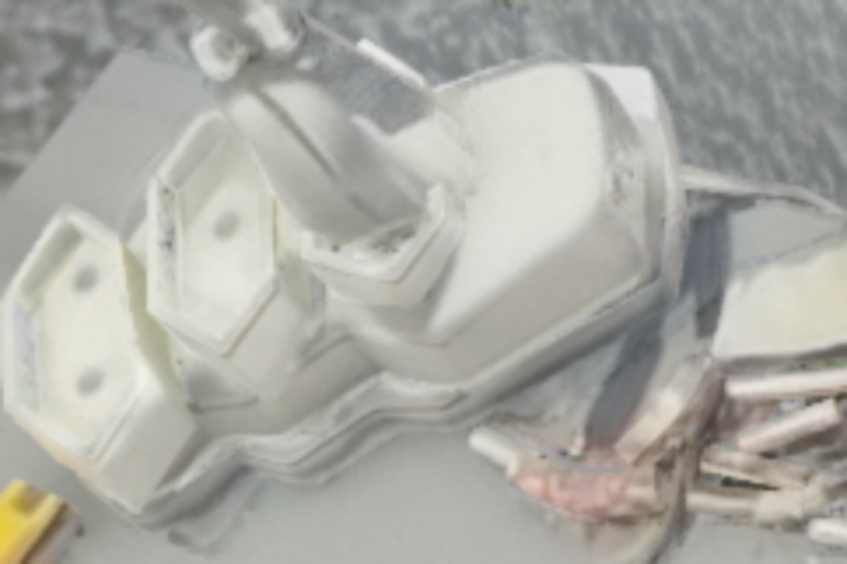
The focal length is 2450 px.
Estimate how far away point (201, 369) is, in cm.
38.0
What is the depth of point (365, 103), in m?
0.353
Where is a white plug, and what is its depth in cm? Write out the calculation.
Location: (341, 120)
Edge pixels: (252, 156), (391, 68)
Size in the image = √((391 - 252)² + (156 - 68)²) = 165 px
True size ≈ 2.4 cm
Distance from the camera = focal length · true size / size in the image = 2450 · 2.4 / 165 = 35.6 cm
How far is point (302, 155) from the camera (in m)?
0.355
